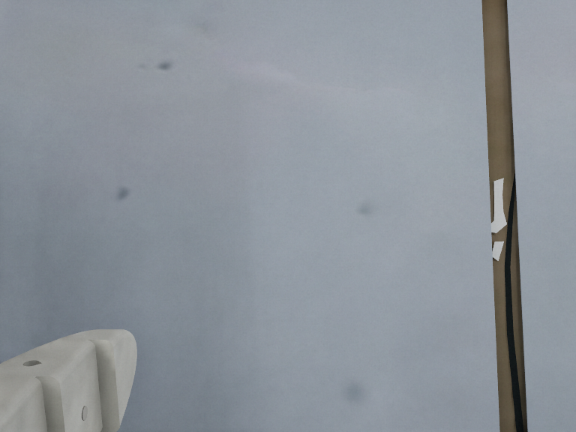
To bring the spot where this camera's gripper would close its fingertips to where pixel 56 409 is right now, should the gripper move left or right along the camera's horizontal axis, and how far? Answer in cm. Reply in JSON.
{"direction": "left", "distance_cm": 1.8}

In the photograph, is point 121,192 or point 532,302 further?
point 121,192

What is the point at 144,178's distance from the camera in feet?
0.507

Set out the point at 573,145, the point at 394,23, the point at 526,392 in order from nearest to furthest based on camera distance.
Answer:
the point at 526,392, the point at 573,145, the point at 394,23

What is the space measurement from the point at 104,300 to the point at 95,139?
0.047 m

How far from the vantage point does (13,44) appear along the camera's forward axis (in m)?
0.179

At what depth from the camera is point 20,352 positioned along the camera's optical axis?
139 millimetres

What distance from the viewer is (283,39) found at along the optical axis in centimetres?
16.8

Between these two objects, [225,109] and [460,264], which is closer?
[460,264]

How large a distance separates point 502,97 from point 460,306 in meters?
0.060

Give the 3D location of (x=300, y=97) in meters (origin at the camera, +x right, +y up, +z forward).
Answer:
(0.003, 0.032, 0.159)

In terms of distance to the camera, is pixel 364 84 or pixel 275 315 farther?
pixel 364 84

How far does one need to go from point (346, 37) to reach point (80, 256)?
9.4 centimetres

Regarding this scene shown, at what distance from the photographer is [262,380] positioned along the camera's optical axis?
0.130 metres

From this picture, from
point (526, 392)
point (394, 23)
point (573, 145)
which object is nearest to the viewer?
point (526, 392)

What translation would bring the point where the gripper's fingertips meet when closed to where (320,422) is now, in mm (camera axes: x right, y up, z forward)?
(10, -28, 49)

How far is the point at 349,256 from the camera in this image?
139 millimetres

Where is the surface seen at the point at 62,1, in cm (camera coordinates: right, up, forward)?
(-7.1, 6.8, 18.4)

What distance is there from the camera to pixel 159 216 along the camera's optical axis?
0.149m

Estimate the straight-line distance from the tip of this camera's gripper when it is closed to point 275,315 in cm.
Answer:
6.0

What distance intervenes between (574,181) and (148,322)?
10.7 cm

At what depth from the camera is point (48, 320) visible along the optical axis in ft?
0.464

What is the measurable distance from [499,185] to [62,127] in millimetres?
119

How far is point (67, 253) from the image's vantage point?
14.8cm

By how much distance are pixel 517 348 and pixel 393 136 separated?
5.9cm

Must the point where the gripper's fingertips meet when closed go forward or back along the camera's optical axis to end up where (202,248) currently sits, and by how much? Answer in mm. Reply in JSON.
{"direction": "forward", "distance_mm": 69}

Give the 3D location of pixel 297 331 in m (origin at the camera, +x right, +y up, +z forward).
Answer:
(0.002, -0.026, 0.133)
